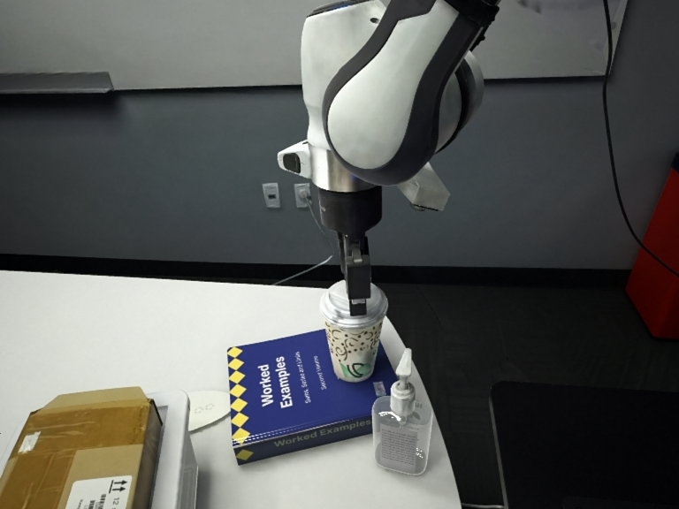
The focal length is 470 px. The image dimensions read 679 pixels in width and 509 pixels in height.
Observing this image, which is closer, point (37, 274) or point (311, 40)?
point (311, 40)

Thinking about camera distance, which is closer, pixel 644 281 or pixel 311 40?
pixel 311 40

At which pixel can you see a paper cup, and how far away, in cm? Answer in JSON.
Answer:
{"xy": [354, 361], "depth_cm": 65.4}

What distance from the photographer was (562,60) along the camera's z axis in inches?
60.93

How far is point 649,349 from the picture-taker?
173.6cm

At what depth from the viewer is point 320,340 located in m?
0.756

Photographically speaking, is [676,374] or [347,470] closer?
[347,470]

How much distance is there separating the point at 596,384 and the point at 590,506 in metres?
1.393

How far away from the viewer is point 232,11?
1.599 m

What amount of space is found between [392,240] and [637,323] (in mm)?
1013

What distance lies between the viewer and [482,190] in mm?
1861

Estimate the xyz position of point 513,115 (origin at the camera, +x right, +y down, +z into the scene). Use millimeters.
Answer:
(623, -499, 1688)

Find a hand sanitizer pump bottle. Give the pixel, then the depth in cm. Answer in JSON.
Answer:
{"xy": [396, 444], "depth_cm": 57.4}

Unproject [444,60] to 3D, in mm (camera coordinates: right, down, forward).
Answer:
(70, -130, 315)

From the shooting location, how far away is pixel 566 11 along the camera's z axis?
4.823 ft

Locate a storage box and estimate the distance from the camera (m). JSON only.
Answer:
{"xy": [171, 439], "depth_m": 0.527}

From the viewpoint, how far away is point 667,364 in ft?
5.486

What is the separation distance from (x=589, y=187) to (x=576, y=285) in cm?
46.5

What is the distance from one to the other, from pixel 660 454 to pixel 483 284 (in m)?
1.673

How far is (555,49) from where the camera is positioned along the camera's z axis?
1532mm
